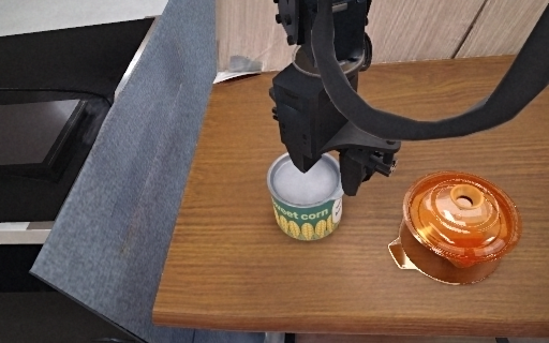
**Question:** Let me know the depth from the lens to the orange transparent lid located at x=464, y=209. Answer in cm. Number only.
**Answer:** 28.4

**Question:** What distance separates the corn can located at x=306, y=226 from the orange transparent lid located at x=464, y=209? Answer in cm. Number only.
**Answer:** 12.7

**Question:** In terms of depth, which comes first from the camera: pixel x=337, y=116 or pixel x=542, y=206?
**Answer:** pixel x=337, y=116

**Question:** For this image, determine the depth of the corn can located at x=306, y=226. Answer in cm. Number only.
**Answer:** 33.4

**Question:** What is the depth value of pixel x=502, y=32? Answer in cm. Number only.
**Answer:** 47.0

